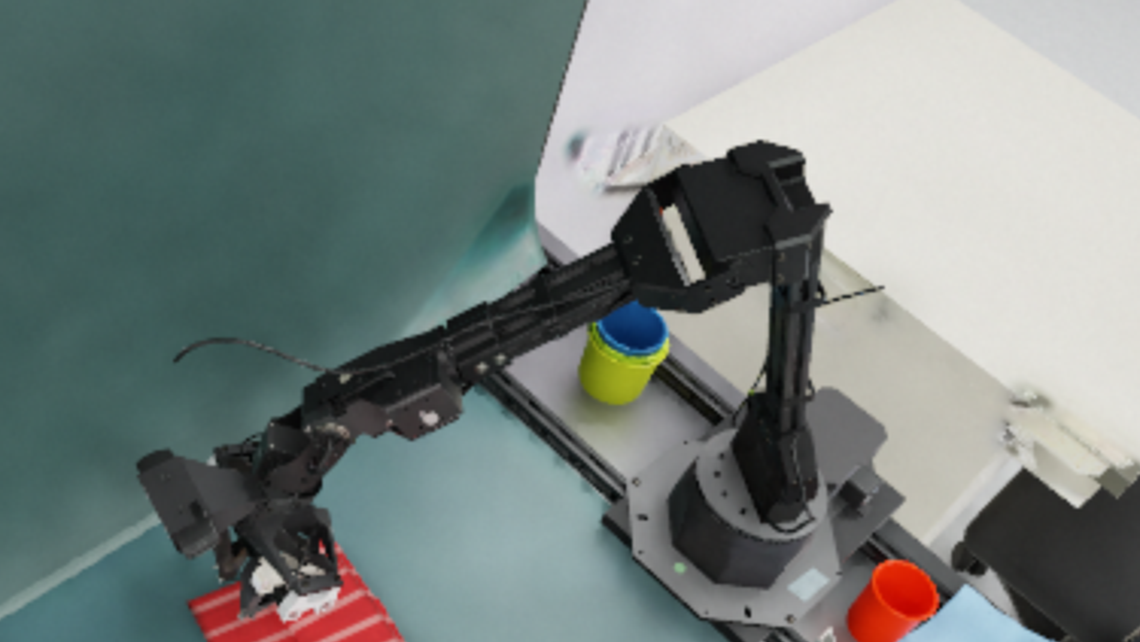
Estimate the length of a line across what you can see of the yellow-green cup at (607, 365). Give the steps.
Actual size ≈ 7.4 cm
Edge pixels: (580, 357), (650, 379)
Size in pixels = √((650 − 580)² + (379 − 357)²) = 73 px
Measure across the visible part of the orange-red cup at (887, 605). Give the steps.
Actual size ≈ 8.6 cm
Edge pixels: (855, 638), (922, 572)
Size in pixels = √((922 − 855)² + (638 − 572)²) = 94 px
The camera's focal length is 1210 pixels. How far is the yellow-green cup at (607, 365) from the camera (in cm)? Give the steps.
Distance from the camera = focal length × actual size / size in pixels = 1210 × 7.4 / 73 = 122.7 cm
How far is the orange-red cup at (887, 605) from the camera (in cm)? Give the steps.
Distance from the camera = focal length × actual size / size in pixels = 1210 × 8.6 / 94 = 110.7 cm
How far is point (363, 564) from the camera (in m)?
1.067
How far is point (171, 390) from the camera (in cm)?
103.2
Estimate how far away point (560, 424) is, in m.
1.186
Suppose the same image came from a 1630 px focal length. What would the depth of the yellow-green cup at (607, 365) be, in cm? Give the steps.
Distance from the camera = focal length × actual size / size in pixels = 1630 × 7.4 / 73 = 165.2 cm
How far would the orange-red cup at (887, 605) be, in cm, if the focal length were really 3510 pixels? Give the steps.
Distance from the camera = focal length × actual size / size in pixels = 3510 × 8.6 / 94 = 321.1 cm
